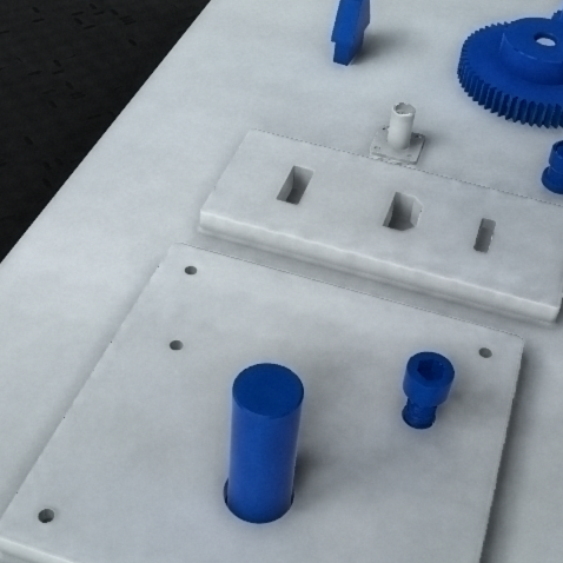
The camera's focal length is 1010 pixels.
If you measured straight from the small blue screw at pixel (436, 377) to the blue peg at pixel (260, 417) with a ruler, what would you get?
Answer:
6.3 cm
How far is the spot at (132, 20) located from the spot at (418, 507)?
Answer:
26.6 cm
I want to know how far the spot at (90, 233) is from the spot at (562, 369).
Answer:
15.2 cm
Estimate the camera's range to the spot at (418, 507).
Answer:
24.9 cm
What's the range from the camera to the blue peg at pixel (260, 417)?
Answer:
21.6 cm
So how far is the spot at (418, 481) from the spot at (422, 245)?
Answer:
8.9 cm
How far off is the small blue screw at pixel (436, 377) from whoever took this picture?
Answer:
26.0 cm
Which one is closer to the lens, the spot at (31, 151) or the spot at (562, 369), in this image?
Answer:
the spot at (562, 369)
